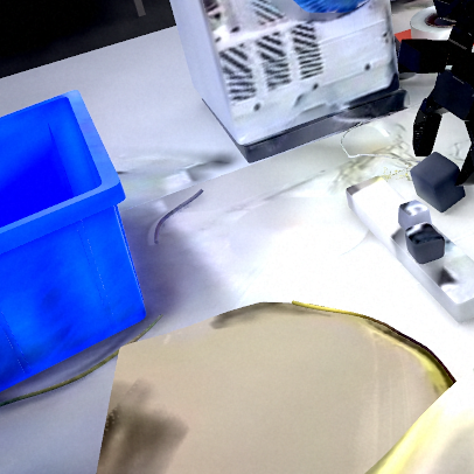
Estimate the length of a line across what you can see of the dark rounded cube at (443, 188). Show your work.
Real size: about 7.5 cm
Edge pixels: (422, 160), (455, 204)
Size in the image = sqrt((455 - 422)^2 + (204 - 160)^2) = 55 px
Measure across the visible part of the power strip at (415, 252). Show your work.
Real size: about 6.5 cm
Edge pixels: (402, 265), (440, 230)
Size in the image = sqrt((440 - 402)^2 + (265 - 230)^2) = 52 px
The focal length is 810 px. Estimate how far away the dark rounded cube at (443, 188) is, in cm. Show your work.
Depth = focal length * real size / size in the image = 810 * 7.5 / 55 = 110.5 cm
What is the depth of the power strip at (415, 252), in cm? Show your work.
Depth = focal length * real size / size in the image = 810 * 6.5 / 52 = 101.2 cm
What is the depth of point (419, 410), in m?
0.75
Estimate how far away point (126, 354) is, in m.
0.79
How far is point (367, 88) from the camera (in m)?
1.33
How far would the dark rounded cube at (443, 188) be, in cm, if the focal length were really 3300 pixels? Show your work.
Depth = focal length * real size / size in the image = 3300 * 7.5 / 55 = 450.0 cm
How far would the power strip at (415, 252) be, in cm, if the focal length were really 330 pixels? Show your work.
Depth = focal length * real size / size in the image = 330 * 6.5 / 52 = 41.2 cm
